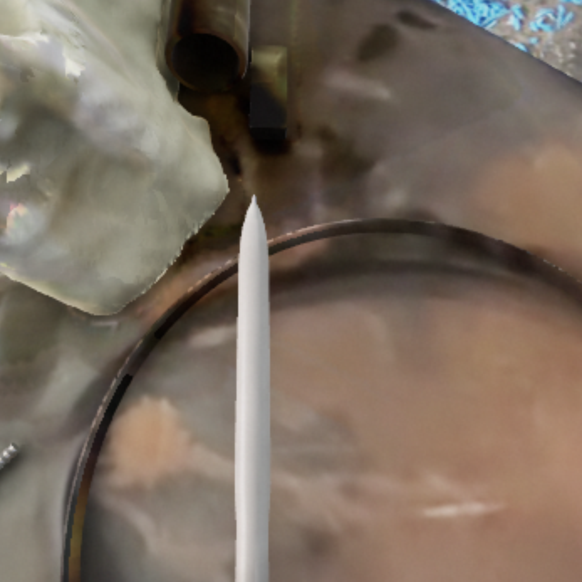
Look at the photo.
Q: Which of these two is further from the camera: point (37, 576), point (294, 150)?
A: Point (294, 150) is further.
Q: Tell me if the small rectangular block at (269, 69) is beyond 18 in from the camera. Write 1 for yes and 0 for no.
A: 0
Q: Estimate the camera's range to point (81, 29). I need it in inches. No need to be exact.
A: Maybe 7 in.
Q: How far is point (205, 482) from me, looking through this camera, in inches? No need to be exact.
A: Close to 8 in.
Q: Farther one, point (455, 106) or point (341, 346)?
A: Point (455, 106), by depth.
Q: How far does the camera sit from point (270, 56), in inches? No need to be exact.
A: Maybe 11 in.
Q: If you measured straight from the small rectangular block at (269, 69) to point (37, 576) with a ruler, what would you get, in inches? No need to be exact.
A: I get 11 in.
